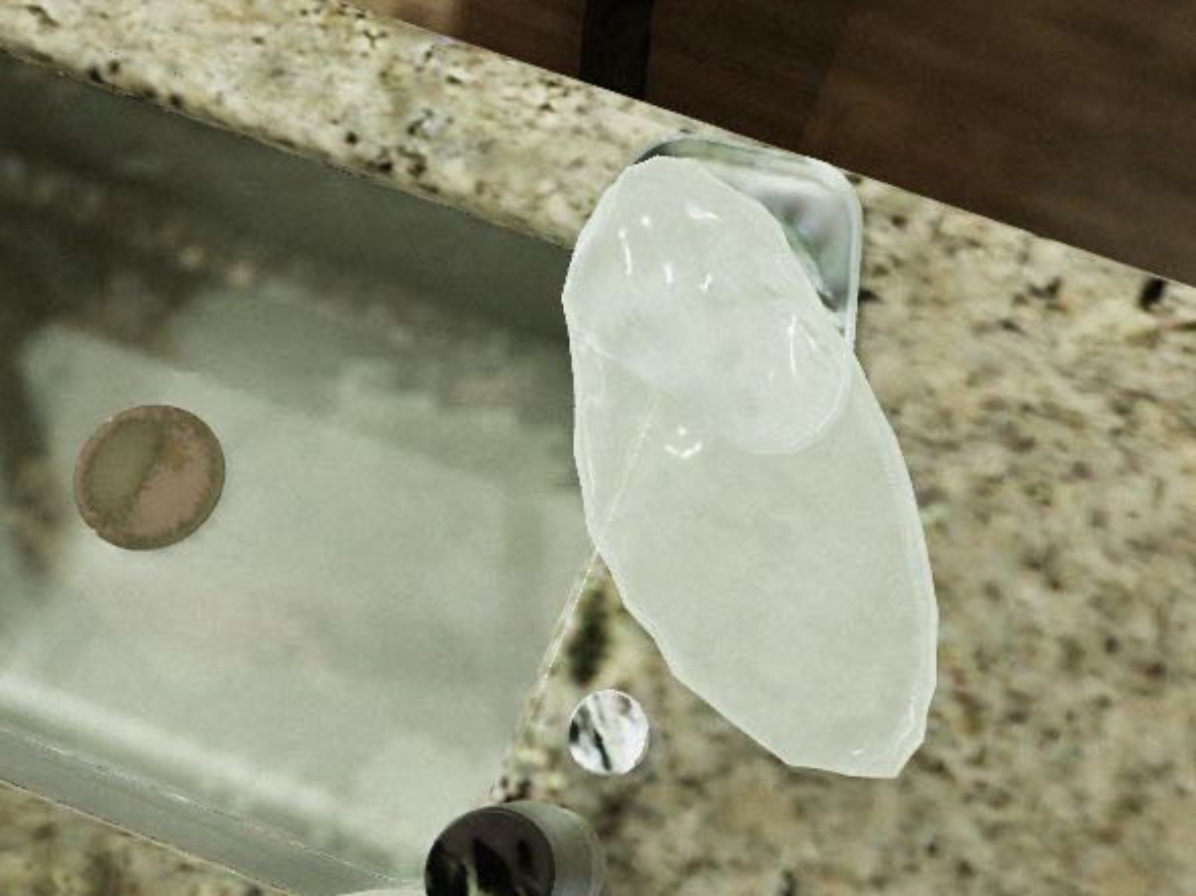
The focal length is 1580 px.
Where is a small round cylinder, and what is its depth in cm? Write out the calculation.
Pixel: (611, 730)
Edges: (589, 695), (627, 772)
Span in pixels = √((627 − 589)² + (772 − 695)²) = 86 px
True span ≈ 4.6 cm
Depth = focal length × true span / span in pixels = 1580 × 4.6 / 86 = 84.5 cm
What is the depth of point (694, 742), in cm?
88.7
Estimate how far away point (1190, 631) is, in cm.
90.2
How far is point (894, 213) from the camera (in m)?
0.97
